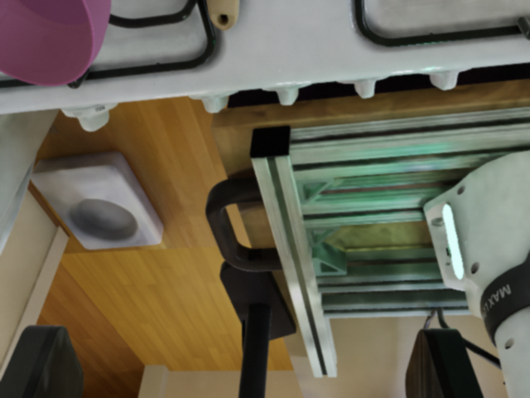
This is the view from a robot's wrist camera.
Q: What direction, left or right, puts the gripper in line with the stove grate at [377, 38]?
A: right
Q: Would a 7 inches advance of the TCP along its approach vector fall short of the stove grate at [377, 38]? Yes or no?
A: Yes.
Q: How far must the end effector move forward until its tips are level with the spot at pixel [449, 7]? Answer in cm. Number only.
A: 32.1
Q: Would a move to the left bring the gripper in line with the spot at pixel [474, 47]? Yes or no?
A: No.
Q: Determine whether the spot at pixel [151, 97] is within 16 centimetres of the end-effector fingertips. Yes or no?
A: No.
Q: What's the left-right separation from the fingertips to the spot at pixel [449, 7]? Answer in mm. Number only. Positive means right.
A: 140
